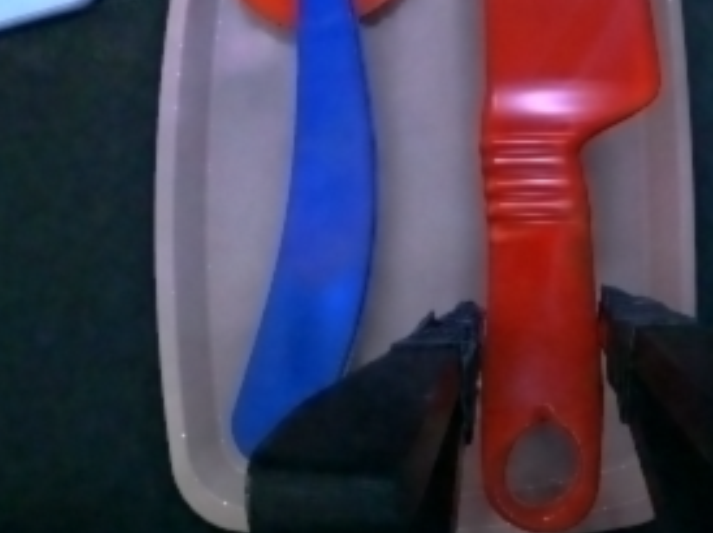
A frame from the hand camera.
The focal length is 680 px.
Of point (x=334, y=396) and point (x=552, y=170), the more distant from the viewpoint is point (x=552, y=170).
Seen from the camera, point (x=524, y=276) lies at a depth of 13.6 centimetres.
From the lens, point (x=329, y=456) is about 7.9 centimetres away.
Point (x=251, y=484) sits 7.7 centimetres from the camera.
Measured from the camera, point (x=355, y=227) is 18.0 centimetres away.
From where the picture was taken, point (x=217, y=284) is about 19.9 centimetres away.
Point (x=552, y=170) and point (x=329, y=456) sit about 8.3 centimetres from each other.
